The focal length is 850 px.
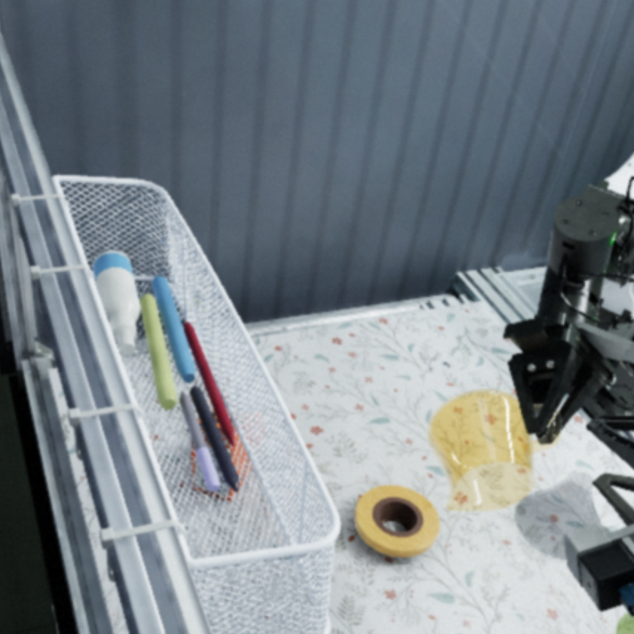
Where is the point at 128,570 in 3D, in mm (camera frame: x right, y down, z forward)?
(-83, 112, 365)

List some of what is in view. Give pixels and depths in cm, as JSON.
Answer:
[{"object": "blue marker", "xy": [159, 288], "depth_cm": 71.0}, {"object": "red pen", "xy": [216, 401], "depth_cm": 61.3}, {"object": "green marker", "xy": [162, 382], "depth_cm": 60.7}, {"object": "black pen", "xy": [219, 449], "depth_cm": 57.0}, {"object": "yellow glass coffee pot", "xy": [484, 435], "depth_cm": 77.6}]

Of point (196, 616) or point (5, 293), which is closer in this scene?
point (196, 616)

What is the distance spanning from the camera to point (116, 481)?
407 millimetres

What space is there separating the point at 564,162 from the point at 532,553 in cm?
69.2

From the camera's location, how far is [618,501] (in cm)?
63.3

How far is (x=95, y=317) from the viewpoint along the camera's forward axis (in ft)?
1.677

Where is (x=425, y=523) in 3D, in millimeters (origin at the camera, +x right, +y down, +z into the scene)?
(127, 242, 983)

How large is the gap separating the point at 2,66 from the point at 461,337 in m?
0.783

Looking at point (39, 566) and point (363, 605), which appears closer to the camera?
point (363, 605)

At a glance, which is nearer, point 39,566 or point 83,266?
point 83,266

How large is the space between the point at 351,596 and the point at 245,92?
2.117 feet

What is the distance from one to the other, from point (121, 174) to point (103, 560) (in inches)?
19.79

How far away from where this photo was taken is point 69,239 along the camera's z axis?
0.577 metres

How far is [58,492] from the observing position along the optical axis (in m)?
1.020

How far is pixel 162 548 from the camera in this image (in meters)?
0.377

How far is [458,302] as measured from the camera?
1.439 meters

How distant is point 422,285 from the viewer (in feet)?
4.827
